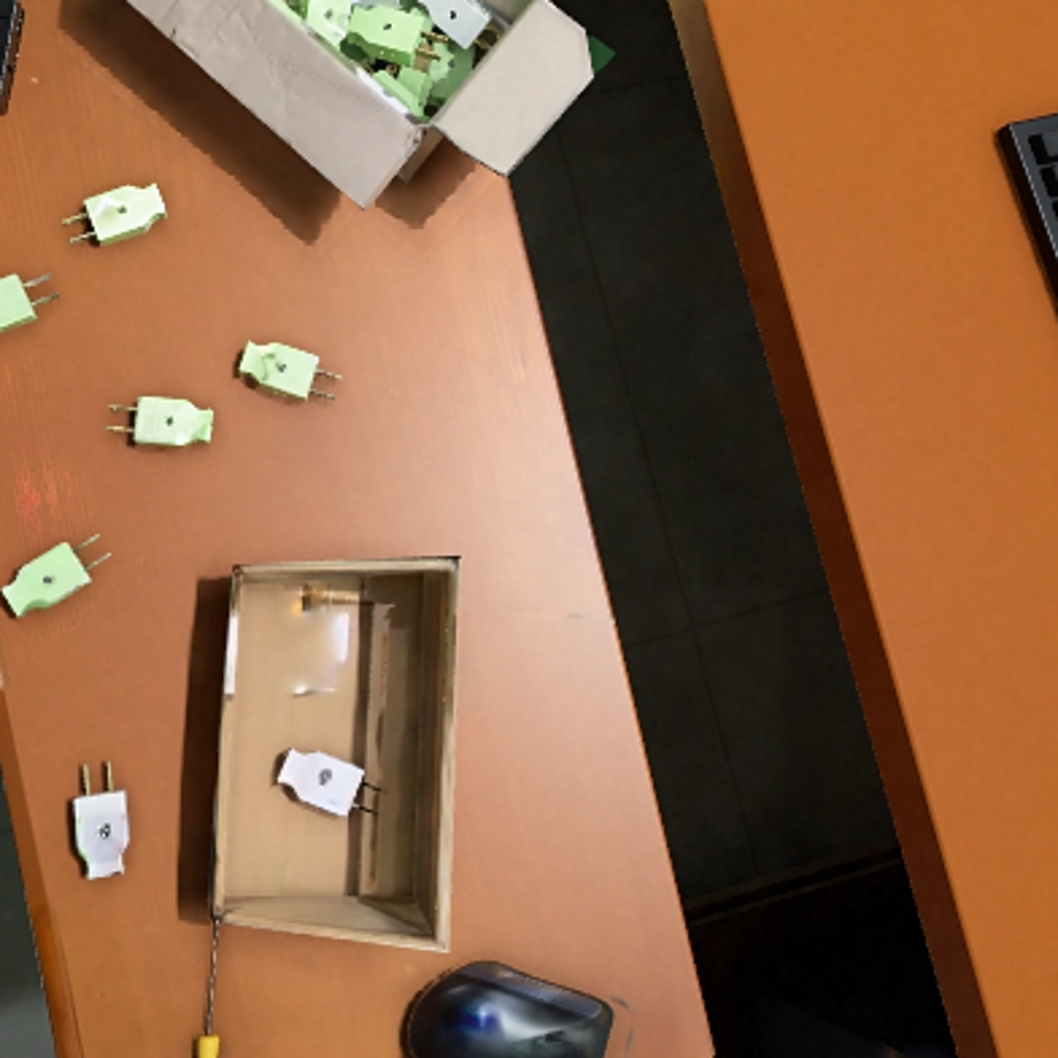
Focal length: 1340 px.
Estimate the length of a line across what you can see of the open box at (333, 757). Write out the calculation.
Real size ≈ 19.2 cm
Edge pixels: (328, 936), (340, 561)
Size in the image = √((340 - 328)² + (936 - 561)²) = 375 px
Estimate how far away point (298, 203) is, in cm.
84.4
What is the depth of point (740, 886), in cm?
134.3
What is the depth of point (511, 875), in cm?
78.8
